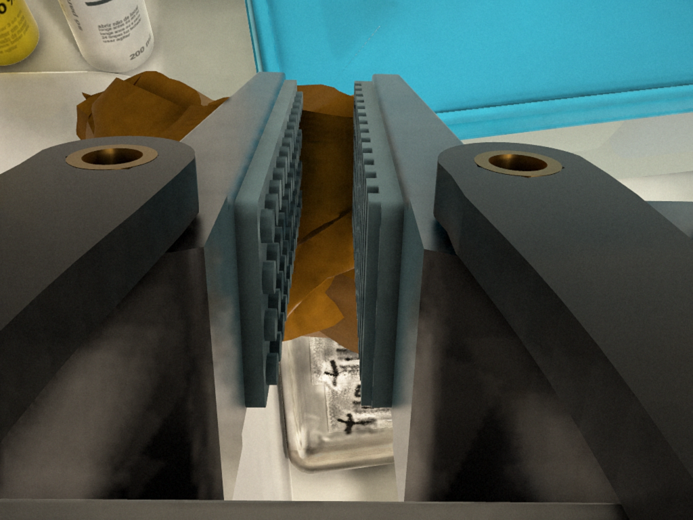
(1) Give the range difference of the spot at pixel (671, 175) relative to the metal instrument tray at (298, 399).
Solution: 3.2 in
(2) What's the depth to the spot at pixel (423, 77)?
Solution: 11.9 in
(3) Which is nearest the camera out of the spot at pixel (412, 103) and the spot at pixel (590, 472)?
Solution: the spot at pixel (590, 472)
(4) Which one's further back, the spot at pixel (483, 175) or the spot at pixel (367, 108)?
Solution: the spot at pixel (367, 108)
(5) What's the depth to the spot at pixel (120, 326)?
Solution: 1.7 in
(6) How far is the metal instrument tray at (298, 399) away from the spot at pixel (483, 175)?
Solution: 13.3 in
